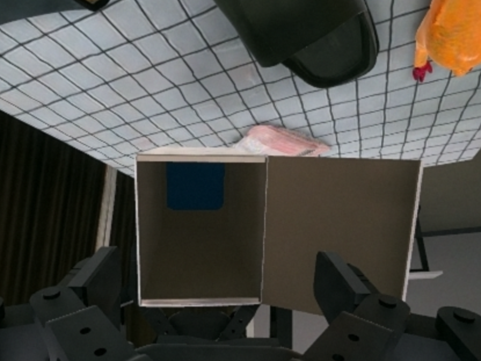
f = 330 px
<question>What lateral and vertical jog brings the TCP onto the line toward the orange rubber chicken?</question>
<answer>20.6 cm to the right and 14.5 cm up</answer>
<question>Compared with the jaws, is the spot at pixel (206, 193) on the left or the right?</question>
<answer>Left</answer>
<question>What is the depth gap between the gripper fingertips and the orange rubber chicken, along the approach direction only?</question>
<answer>18.6 cm</answer>
<question>What's the along-axis gap between the gripper tips and the spot at pixel (206, 193)?</question>
<answer>19.2 cm</answer>
